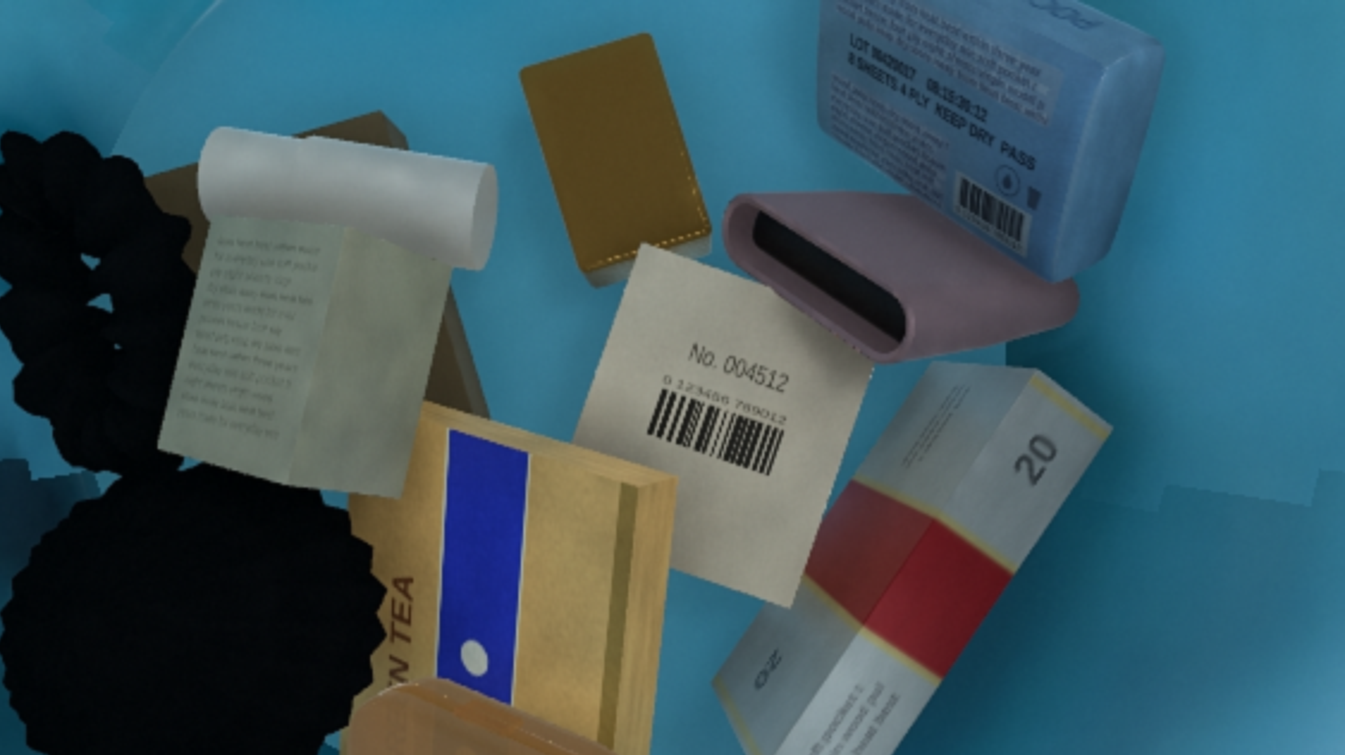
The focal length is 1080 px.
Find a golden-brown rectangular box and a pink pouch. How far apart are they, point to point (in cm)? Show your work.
Golden-brown rectangular box: pixel (629, 151), depth ~ 22.8 cm
Pink pouch: pixel (830, 244), depth ~ 19.9 cm
Offset across the image ~ 4.8 cm
Depth offset = 22.8 - 19.9 = 2.9 cm
Total distance = sqrt(offset across the image**2 + depth offset**2) = sqrt(4.8**2 + 2.9**2) = 5.6 cm
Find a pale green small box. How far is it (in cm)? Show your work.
Location: (357, 347)
Opposite edges: (276, 482), (337, 224)
Apparent span = sqrt((337 - 276)**2 + (482 - 224)**2) = 265 px
Actual span ~ 4.7 cm
Depth = focal length * actual span / apparent span = 1080 * 4.7 / 265 = 19.2 cm
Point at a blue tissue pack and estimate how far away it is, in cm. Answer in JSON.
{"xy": [1033, 101], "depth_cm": 19.0}
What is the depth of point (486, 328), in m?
0.252
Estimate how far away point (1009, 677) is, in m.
0.214
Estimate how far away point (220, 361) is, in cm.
20.1
